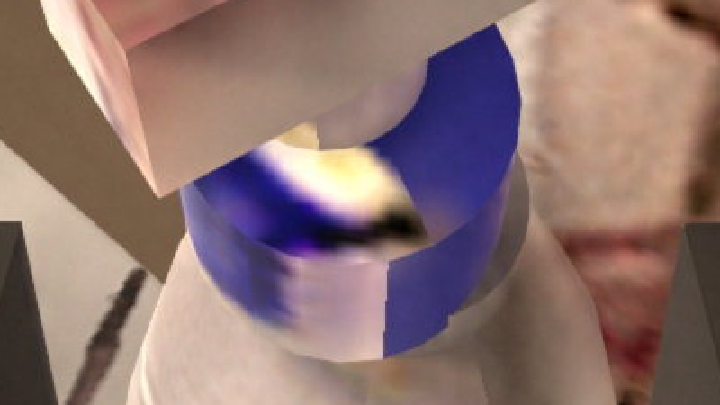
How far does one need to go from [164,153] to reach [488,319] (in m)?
0.049

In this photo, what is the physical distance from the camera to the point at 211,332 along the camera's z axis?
15.0cm

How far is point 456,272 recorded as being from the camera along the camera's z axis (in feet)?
0.395

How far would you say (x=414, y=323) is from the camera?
0.406 feet

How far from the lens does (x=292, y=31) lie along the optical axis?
0.298 ft

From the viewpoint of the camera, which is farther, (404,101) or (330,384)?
(330,384)

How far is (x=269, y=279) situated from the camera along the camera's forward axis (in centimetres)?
11.8

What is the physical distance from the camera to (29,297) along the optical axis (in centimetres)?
10.5

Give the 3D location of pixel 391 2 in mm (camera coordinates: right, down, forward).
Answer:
(2, -13, 95)

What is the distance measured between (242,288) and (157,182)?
2.9 centimetres

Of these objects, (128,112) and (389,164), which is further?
(389,164)

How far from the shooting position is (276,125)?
0.099 m

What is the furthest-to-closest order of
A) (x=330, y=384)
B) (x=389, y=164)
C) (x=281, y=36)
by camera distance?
(x=330, y=384) > (x=389, y=164) > (x=281, y=36)

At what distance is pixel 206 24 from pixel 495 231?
0.047 metres

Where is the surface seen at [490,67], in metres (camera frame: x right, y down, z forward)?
(0.011, -0.011, 0.120)

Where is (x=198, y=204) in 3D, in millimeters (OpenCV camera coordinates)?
(-13, 0, 118)

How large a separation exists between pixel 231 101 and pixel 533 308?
57mm

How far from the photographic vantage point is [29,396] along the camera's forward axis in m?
0.105

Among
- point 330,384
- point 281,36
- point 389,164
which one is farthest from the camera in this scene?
point 330,384

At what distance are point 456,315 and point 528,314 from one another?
1.5cm

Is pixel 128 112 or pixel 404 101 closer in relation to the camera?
pixel 128 112

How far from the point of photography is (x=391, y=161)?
11.4 centimetres
